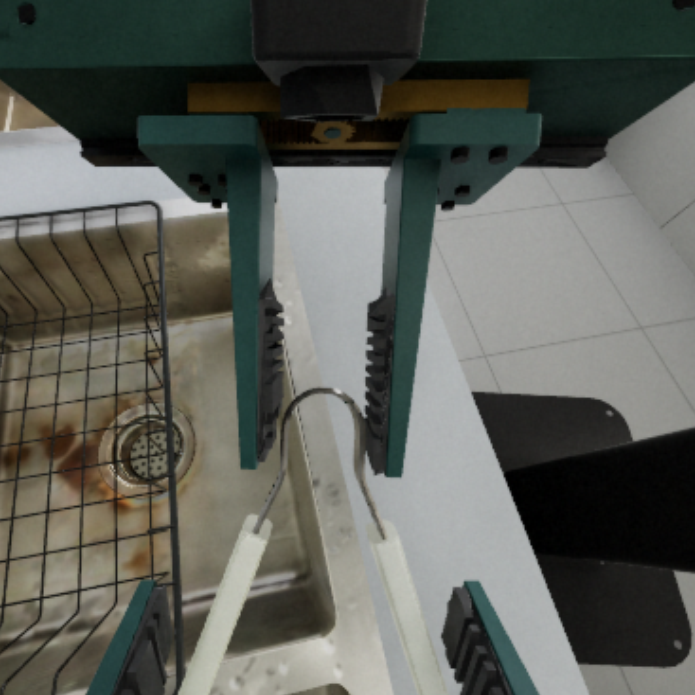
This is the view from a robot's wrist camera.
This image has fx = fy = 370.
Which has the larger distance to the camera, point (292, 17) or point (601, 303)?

point (601, 303)

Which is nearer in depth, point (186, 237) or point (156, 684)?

point (156, 684)

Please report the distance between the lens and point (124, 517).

roughly 0.351 m

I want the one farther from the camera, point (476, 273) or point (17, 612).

point (476, 273)

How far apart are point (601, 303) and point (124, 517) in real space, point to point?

roughly 1.644 m

